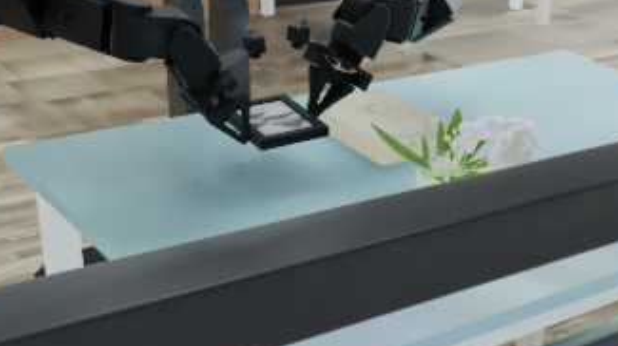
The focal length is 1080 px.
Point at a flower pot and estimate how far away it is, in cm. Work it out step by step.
Position in the image: (445, 168)
Opposite edges: (399, 154), (532, 123)
Span in the image = sqrt((532 - 399)^2 + (154 - 123)^2) = 137 px
Actual span ≈ 19.0 cm
Depth = focal length * actual span / span in the image = 1080 * 19.0 / 137 = 149.8 cm
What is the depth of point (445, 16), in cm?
181.5
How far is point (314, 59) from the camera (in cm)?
165.3
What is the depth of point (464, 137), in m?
1.45
